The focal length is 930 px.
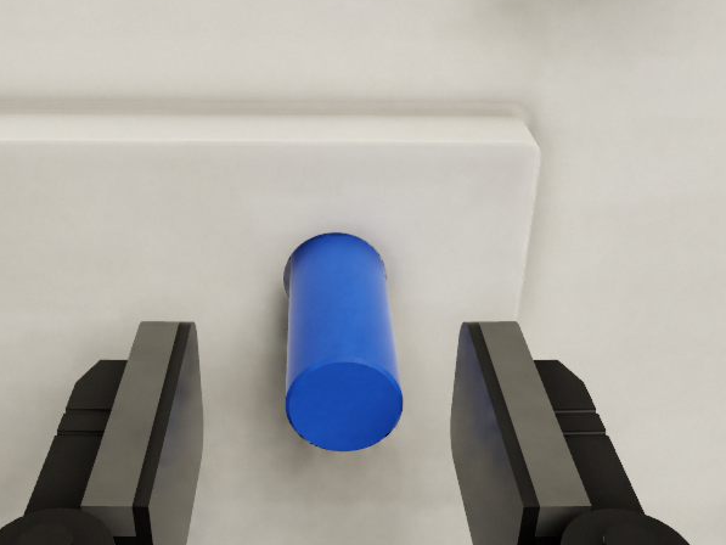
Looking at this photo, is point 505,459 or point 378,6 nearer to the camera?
point 505,459

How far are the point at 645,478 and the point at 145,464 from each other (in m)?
0.13

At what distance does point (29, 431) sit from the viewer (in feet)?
0.54

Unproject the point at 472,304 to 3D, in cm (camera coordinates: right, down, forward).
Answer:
(1.8, 0.6, 15.8)

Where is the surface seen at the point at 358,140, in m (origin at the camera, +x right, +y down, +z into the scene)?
(-0.001, -0.020, 0.143)

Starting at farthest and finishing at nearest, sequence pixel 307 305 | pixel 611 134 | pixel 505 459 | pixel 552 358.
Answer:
pixel 552 358 → pixel 611 134 → pixel 307 305 → pixel 505 459

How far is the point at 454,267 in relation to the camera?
0.506 feet

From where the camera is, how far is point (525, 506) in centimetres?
9.0

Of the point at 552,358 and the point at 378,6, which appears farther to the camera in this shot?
the point at 552,358

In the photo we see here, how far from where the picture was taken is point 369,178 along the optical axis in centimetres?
14.6

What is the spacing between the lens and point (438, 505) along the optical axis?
0.18 meters

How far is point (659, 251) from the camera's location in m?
0.17

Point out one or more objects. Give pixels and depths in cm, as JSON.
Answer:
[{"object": "blue peg", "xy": [333, 293], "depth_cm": 13.4}]

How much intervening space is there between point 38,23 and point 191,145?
3.2 cm

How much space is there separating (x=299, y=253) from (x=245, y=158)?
0.72 inches

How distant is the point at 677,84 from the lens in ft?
0.51

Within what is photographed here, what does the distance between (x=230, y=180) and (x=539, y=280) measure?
0.201 ft

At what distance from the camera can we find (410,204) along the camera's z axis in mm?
148
